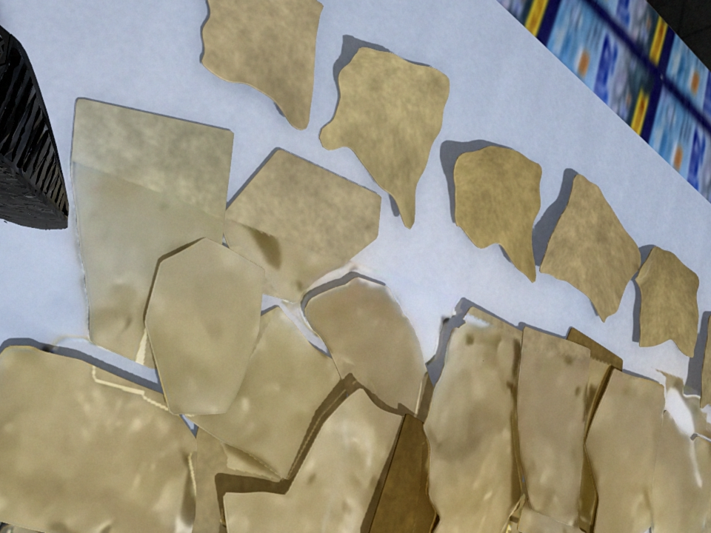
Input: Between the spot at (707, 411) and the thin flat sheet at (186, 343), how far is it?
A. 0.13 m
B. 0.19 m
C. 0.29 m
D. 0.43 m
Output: D.
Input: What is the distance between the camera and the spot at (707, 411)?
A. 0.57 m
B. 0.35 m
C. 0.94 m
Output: A.
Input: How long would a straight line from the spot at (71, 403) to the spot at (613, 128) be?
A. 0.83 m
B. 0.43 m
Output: B.
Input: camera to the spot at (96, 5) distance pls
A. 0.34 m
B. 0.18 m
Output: A.
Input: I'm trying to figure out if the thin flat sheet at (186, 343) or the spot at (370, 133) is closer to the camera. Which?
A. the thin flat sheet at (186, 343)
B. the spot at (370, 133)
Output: A.
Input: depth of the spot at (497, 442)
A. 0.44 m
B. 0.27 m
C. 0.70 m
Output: A.
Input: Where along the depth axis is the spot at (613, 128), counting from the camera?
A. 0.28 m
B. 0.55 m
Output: B.
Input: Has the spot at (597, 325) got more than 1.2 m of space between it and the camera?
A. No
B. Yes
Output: A.
